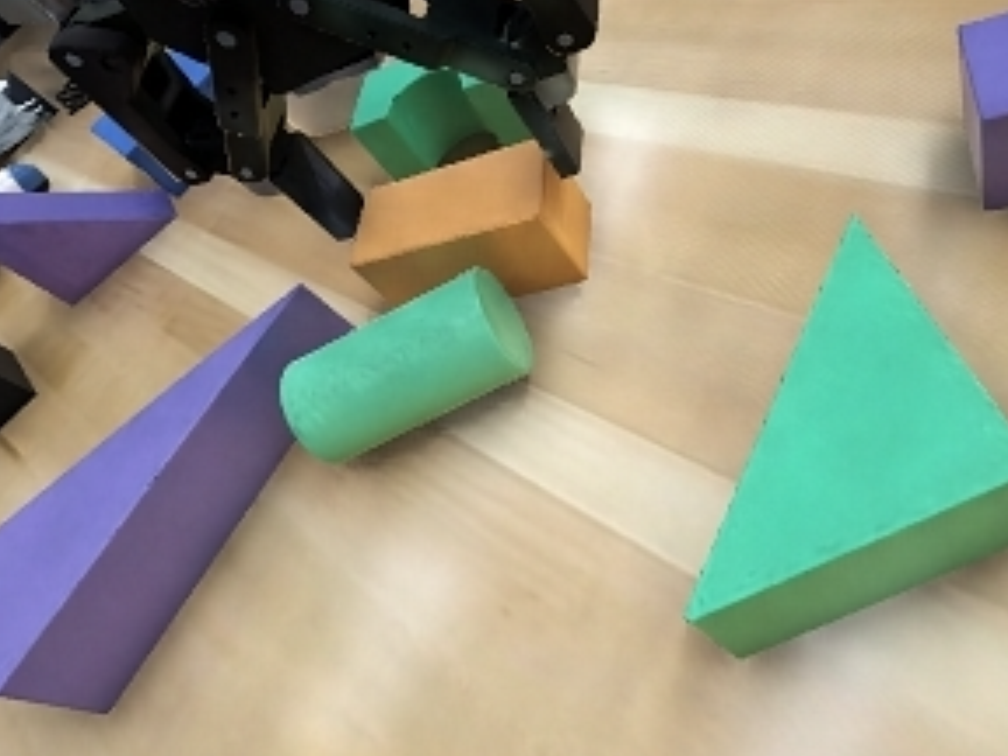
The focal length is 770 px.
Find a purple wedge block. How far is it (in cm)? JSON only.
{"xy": [78, 232], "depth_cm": 40.9}
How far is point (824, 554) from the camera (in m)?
0.150
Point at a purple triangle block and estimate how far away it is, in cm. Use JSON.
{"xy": [96, 572], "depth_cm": 24.1}
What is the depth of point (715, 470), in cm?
21.0
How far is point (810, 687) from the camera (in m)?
0.172
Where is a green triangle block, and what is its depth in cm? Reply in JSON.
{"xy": [876, 505], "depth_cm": 15.1}
